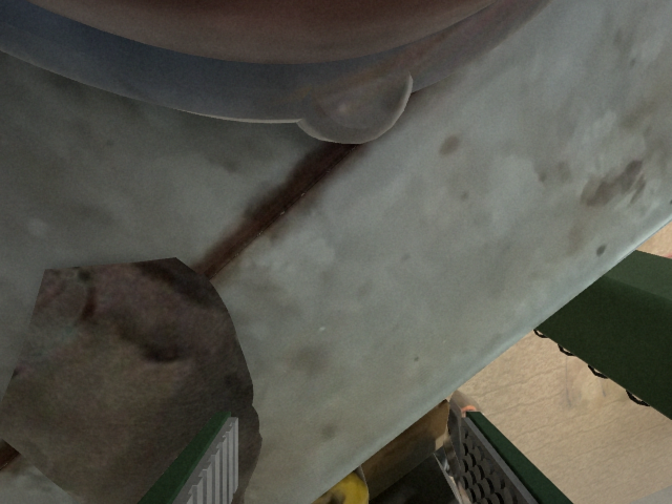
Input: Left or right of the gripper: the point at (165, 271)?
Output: left
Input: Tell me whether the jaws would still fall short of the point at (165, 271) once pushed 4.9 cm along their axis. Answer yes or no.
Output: no
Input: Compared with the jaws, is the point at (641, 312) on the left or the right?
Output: right
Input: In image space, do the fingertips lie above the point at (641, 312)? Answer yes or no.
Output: no
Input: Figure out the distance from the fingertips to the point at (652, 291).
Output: 43.5 cm
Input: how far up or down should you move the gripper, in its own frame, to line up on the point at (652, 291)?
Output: 1.6 cm up
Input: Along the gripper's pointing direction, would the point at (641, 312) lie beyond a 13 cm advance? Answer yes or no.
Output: yes
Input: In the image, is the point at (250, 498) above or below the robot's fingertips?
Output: below
